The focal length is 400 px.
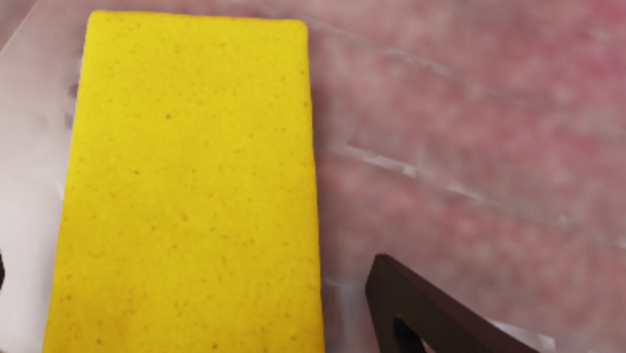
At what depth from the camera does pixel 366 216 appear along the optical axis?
0.145 m

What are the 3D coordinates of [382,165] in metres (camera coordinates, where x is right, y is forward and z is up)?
(0.020, 0.152, 0.005)

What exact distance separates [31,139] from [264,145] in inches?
3.14

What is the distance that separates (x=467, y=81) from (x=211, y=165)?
0.348 ft

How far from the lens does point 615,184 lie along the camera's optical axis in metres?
0.176

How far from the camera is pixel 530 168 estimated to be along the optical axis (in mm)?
167

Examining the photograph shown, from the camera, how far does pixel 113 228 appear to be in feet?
0.325

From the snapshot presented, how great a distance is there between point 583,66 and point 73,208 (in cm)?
18.9

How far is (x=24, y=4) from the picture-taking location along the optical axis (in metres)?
0.118

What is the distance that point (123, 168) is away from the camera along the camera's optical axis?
102 mm

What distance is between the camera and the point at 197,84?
113 millimetres

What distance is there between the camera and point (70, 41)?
0.123m

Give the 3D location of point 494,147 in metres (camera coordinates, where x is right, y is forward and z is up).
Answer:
(0.058, 0.165, 0.012)

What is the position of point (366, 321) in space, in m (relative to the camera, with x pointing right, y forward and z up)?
(0.012, 0.140, -0.043)

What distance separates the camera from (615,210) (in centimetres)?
17.4
